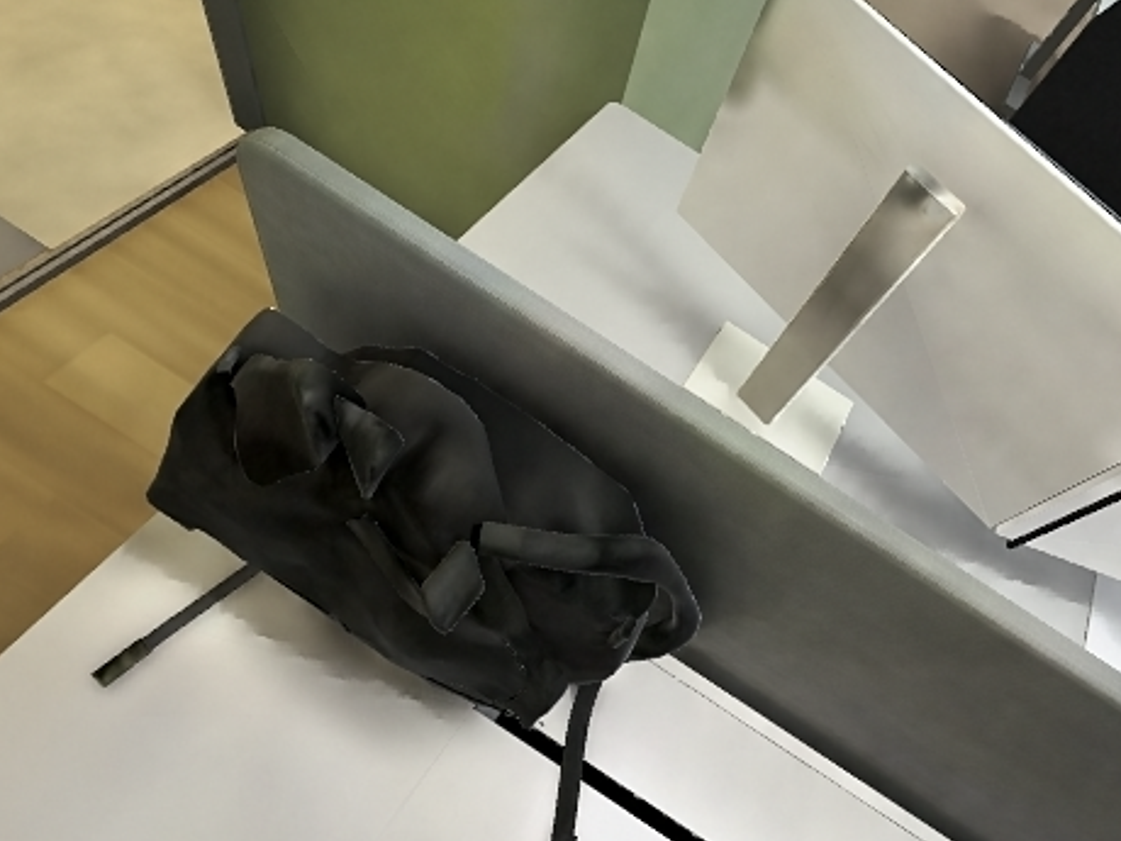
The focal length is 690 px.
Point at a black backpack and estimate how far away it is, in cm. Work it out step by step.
Location: (342, 491)
Endpoints: (156, 474), (621, 667)
Apparent size = √((621 - 156)² + (667 - 474)²) = 503 px
Real size ≈ 39.4 cm
Distance = focal length · real size / apparent size = 690 · 39.4 / 503 = 54.0 cm
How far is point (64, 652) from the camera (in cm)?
67.5
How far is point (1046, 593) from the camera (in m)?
1.02
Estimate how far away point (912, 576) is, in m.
0.50
